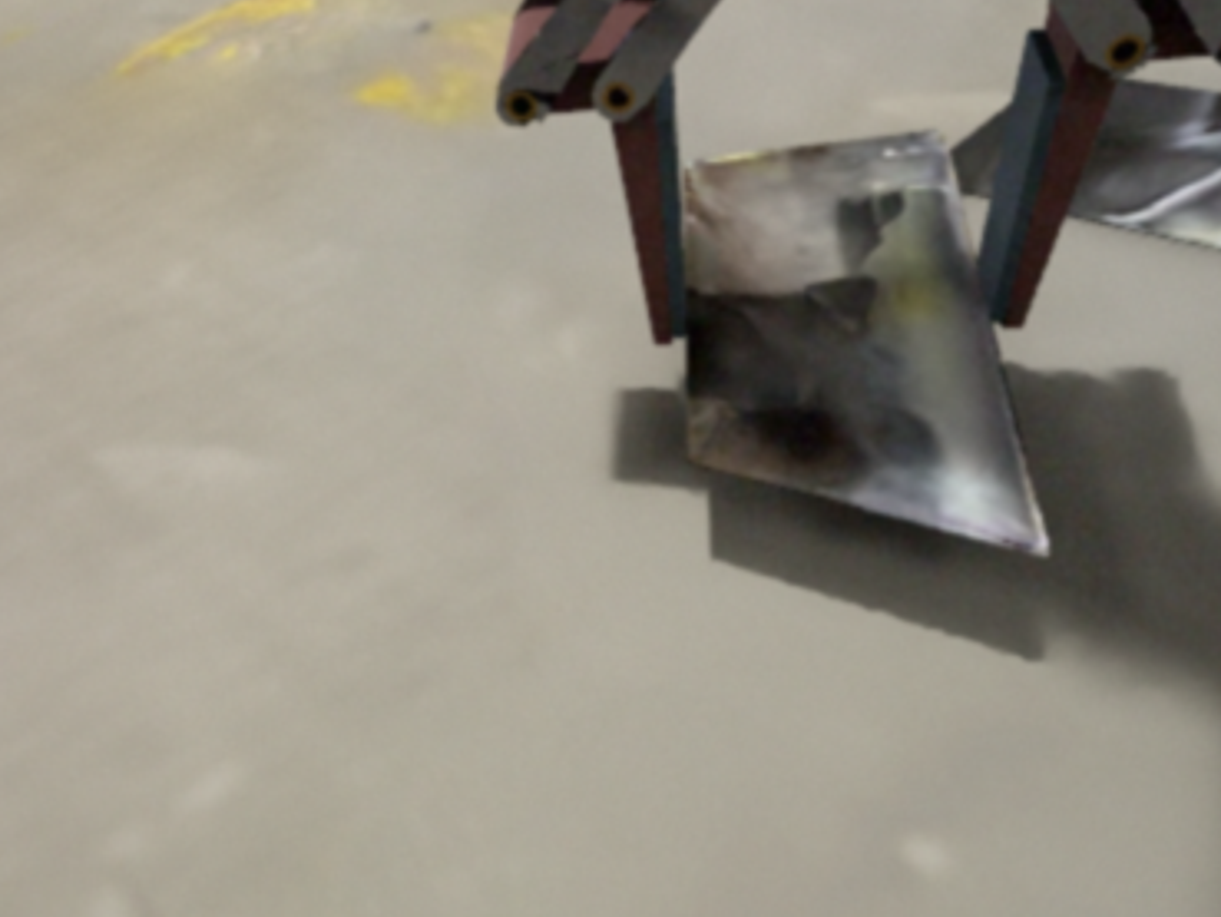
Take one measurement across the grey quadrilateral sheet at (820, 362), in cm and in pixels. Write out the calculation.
Actual size ≈ 6.8 cm
Opposite edges: (685, 379), (998, 341)
Size in the image = √((998 - 685)² + (379 - 341)²) = 315 px
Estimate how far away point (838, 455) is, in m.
0.211
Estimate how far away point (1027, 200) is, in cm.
20.4
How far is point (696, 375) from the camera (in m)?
0.233
